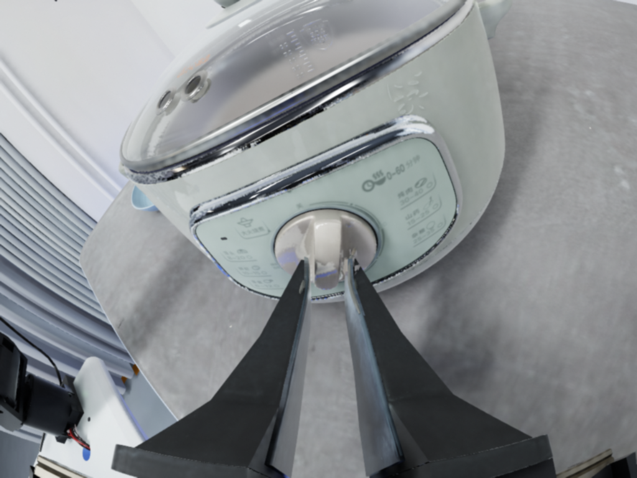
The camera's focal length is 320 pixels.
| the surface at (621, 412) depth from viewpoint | 3 inches |
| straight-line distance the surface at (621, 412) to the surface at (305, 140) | 8 inches |
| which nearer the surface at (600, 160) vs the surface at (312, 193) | the surface at (312, 193) |
